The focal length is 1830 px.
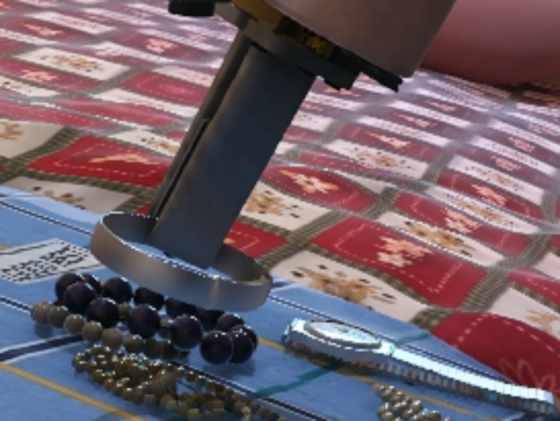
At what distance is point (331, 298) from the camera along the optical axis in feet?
3.104

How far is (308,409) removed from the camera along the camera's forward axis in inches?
28.78

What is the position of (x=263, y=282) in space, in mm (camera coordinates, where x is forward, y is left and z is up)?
(659, 6, -26)

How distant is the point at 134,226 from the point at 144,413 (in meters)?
0.069

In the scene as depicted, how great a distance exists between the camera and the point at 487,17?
249.5 centimetres

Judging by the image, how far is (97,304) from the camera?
2.428 feet

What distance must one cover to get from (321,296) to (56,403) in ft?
0.999

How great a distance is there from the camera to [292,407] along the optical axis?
728mm

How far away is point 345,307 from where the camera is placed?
93.5 centimetres

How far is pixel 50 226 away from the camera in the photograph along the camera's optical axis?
956 mm

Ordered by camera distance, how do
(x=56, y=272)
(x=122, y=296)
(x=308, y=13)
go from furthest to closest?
(x=56, y=272) → (x=122, y=296) → (x=308, y=13)

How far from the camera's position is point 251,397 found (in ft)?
2.391

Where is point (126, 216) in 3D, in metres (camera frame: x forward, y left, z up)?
(0.672, 0.057, -0.002)

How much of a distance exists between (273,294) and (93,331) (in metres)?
0.208

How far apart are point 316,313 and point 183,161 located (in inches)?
9.31

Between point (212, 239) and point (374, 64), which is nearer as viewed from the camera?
point (374, 64)
